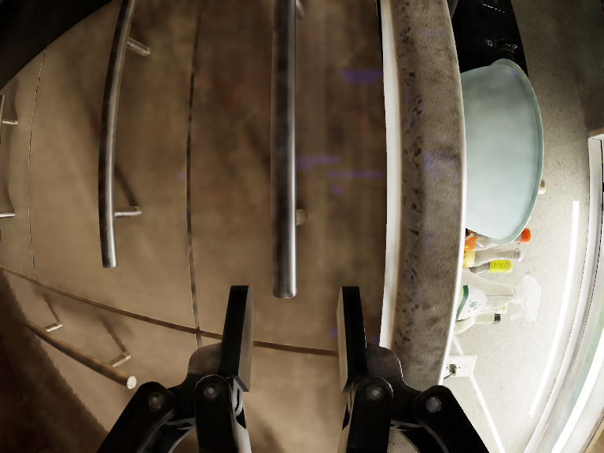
Query: Can you tell me whether the spot at column 92, row 78 or the spot at column 408, row 245 is closer to the camera?
Result: The spot at column 408, row 245
Query: How far is the spot at column 314, row 113 from where the picture was taken?
Result: 16.4 cm
Query: What's the depth to the spot at column 592, row 97?
Result: 50.3 cm
Query: Distance from the spot at column 408, row 245 to the spot at column 92, row 78?
Result: 30.5 cm
Query: What's the distance to the spot at column 14, row 274 from the camera position?
Result: 29.5 cm
Query: Where along the depth axis is the spot at column 42, row 406, counting from the camera?
Result: 34.3 cm
Query: Camera-to-spot at column 403, row 395 range?
Result: 8.1 cm
